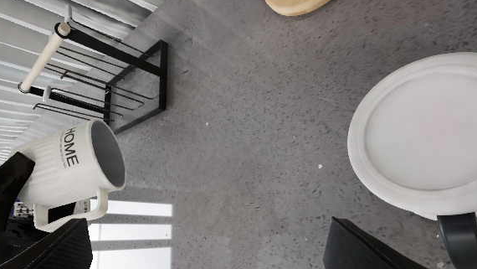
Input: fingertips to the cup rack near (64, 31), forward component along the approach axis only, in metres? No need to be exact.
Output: 0.33
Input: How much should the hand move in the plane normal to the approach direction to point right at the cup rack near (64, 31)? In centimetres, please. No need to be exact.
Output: 19 left, 8 up
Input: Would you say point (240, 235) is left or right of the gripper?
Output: right
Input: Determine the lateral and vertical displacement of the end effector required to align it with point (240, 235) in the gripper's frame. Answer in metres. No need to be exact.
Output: 0.04 right, 0.14 down
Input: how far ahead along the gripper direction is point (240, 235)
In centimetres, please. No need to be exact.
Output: 18
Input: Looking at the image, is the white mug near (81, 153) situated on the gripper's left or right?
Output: left
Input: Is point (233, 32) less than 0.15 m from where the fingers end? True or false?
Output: false
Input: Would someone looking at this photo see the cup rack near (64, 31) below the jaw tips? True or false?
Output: false
